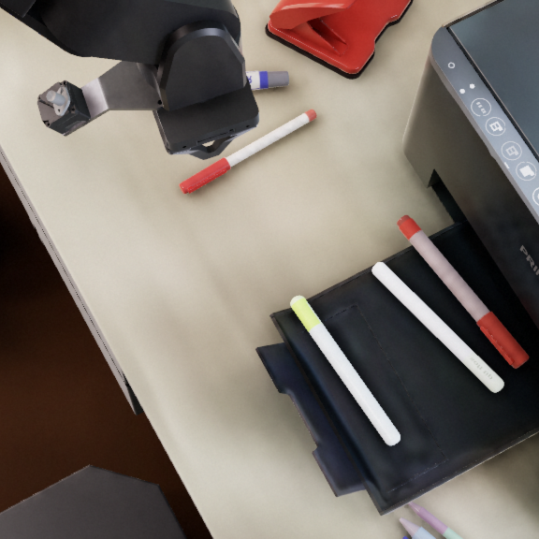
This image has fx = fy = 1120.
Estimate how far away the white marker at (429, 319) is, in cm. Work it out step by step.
True span ≈ 9.9 cm
Edges: (374, 264), (467, 356)
Span in the image = √((467 − 374)² + (356 − 264)²) = 131 px
Distance from the camera = focal length × true span ÷ span in the image = 1120 × 9.9 ÷ 131 = 84.6 cm
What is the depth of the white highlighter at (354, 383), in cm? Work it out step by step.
True span ≈ 10.5 cm
Edges: (314, 326), (396, 443)
Span in the image = √((396 − 314)² + (443 − 326)²) = 143 px
Distance from the camera = focal length × true span ÷ span in the image = 1120 × 10.5 ÷ 143 = 82.2 cm
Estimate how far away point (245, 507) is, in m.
0.839
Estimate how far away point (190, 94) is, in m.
0.720
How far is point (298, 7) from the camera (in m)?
0.931
